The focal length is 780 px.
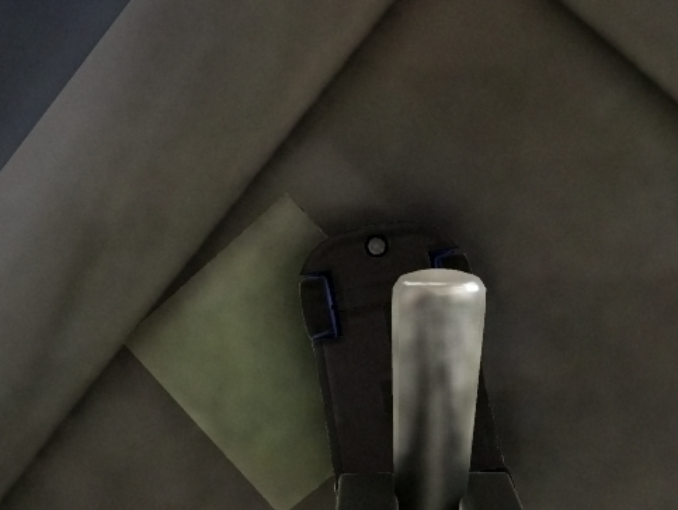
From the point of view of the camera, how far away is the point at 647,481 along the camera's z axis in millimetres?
165

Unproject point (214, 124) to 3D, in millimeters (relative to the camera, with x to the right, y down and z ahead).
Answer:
(-19, -20, 124)

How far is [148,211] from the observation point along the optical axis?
0.419ft

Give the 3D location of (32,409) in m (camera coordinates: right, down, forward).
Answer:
(-0.059, 0.030, 0.155)

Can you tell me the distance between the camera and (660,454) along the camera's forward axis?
164 millimetres

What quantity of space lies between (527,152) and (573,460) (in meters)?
0.07

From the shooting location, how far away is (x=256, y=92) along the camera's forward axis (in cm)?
12.9

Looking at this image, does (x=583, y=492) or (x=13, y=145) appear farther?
(x=583, y=492)

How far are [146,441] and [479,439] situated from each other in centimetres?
8.0

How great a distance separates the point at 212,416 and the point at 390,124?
0.07m

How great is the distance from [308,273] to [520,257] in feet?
0.15

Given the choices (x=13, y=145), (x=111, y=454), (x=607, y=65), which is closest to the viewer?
(x=13, y=145)

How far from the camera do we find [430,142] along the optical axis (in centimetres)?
16.4

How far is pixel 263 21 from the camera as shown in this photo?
10.9 cm

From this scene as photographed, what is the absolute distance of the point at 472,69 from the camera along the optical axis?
16.1 centimetres

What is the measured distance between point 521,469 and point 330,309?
2.26 inches

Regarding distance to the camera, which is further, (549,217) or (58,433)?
(58,433)

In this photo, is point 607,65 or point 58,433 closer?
point 607,65

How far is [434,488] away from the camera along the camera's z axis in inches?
3.56

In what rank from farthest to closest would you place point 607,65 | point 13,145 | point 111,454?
1. point 111,454
2. point 607,65
3. point 13,145

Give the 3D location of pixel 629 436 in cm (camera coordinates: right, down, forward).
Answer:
(6.3, 3.9, 16.4)

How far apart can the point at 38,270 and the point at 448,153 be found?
0.287 feet

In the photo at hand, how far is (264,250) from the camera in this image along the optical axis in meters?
0.17
